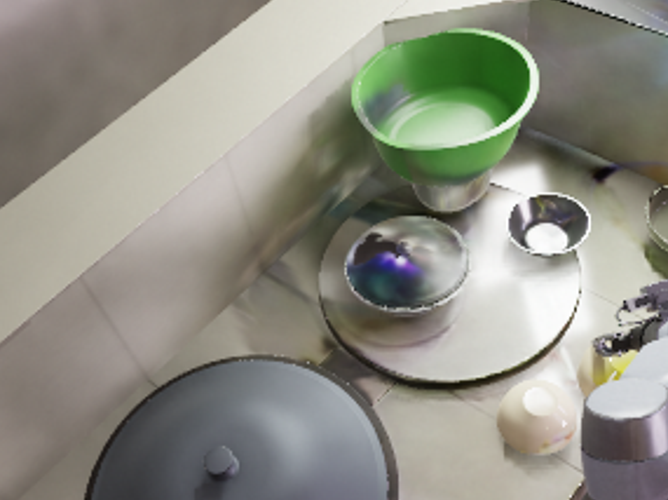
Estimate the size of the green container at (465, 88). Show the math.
True size: about 32.7 cm
Opposite edges: (365, 128), (539, 87)
Size in pixels = sqrt((539 - 365)^2 + (128 - 87)^2) = 179 px
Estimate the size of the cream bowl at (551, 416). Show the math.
True size: about 13.3 cm
Opposite edges: (497, 417), (576, 417)
Size in pixels = 576 - 497 = 79 px
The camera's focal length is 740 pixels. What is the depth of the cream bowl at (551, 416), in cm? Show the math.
Depth = focal length * true size / size in pixels = 740 * 13.3 / 79 = 124.6 cm
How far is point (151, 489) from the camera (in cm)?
125.8
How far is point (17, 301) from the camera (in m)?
1.21
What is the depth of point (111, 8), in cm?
191.5
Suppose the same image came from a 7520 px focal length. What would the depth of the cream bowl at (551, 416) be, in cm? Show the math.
Depth = focal length * true size / size in pixels = 7520 * 13.3 / 79 = 1266.0 cm
